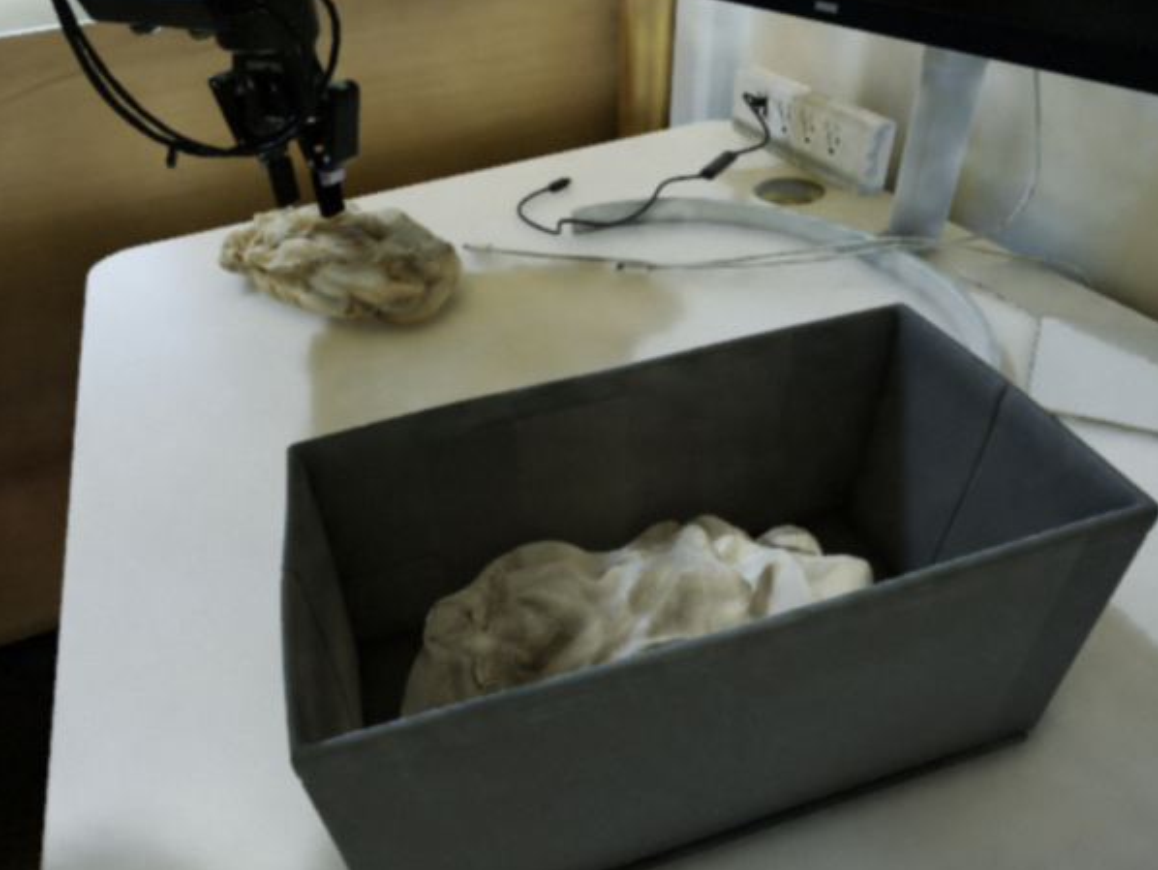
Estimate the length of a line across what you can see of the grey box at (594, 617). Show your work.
True size ≈ 29.2 cm
Edge pixels: (286, 716), (1101, 457)
Apparent size = √((1101 − 286)² + (716 − 457)²) = 855 px
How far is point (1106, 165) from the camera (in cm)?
59.0
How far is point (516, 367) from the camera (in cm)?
59.5
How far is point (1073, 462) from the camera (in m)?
0.292
